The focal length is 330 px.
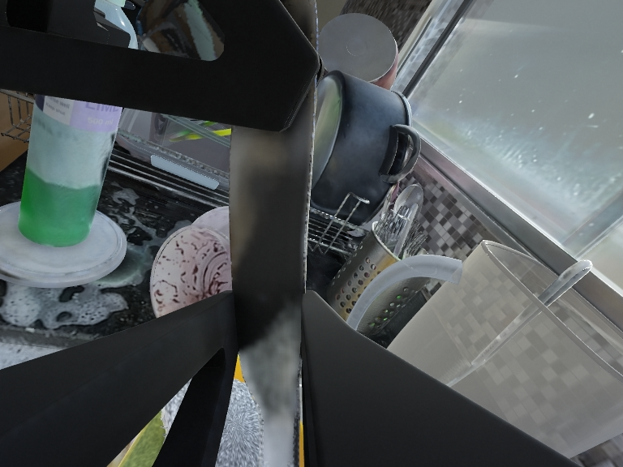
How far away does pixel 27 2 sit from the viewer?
0.232 ft

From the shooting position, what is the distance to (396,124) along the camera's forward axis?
47.8 cm

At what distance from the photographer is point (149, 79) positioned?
0.057m

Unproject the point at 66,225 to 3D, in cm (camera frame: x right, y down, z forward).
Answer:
(-23.5, -0.7, 31.2)

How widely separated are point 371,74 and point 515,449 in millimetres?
654

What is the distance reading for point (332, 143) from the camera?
1.486 ft

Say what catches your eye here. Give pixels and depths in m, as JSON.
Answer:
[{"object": "wire dish rack", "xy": [323, 214], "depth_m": 0.510}, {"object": "green detergent bottle", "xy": [88, 128], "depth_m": 0.266}]

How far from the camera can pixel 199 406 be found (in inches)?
2.50

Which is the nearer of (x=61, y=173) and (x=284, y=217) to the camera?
(x=284, y=217)

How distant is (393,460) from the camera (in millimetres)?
20

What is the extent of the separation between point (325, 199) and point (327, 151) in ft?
0.235

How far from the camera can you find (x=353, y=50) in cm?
60.0

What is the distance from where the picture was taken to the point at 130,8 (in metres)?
0.737

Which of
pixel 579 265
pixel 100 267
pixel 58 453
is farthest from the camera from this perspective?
pixel 100 267

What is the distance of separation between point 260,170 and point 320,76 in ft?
0.069

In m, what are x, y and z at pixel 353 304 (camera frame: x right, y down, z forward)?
(0.060, 0.102, 0.467)

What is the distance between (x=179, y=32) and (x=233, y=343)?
43.3 cm
